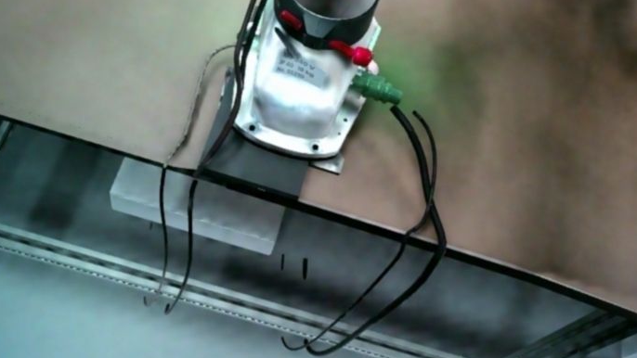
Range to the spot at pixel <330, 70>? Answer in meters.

0.8

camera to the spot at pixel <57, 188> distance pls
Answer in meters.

1.6

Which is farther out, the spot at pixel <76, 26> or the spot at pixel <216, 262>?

spot at pixel <216, 262>

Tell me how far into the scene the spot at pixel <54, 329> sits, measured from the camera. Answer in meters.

1.4

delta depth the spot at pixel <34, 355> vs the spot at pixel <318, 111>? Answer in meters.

0.6

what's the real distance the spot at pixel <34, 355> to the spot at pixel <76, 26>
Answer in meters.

0.8

